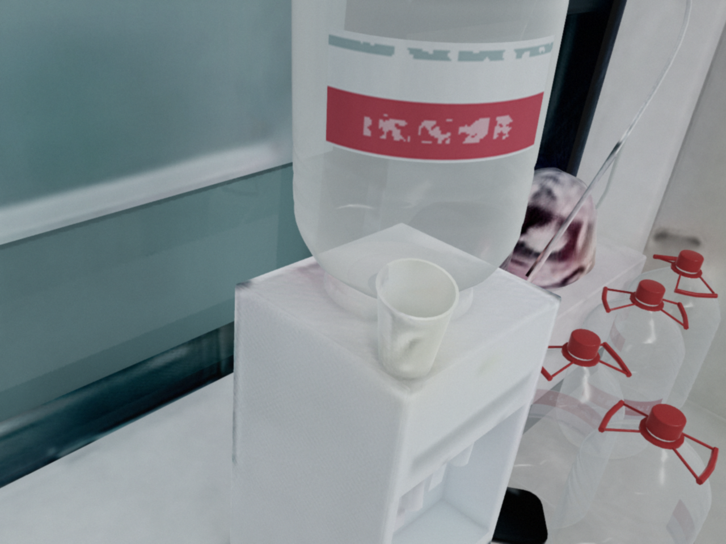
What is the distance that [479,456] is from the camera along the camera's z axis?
3.416ft

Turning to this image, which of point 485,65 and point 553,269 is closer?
point 485,65

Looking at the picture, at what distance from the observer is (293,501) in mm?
900

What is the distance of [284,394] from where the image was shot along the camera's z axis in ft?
2.74

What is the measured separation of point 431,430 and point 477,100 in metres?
0.36

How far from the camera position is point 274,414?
34.01 inches

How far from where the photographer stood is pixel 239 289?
82.8 cm

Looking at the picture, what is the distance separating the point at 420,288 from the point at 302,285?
0.607 feet

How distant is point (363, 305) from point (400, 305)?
0.260ft

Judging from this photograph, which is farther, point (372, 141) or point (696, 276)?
point (696, 276)

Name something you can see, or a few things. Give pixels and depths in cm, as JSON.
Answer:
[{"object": "small white cup", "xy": [413, 330], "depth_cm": 64.4}, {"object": "clear plastic water bottle", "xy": [661, 486], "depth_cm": 124.5}]

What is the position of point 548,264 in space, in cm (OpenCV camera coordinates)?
(46.7, -1.9, 176.8)

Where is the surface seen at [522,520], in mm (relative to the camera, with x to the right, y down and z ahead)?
(315, 493, 1392)

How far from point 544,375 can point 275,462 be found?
0.72 meters

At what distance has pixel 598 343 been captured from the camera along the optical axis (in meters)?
1.44

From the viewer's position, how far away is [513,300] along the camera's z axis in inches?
34.01

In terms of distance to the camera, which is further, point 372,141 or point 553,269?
point 553,269

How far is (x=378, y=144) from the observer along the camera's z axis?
626 millimetres
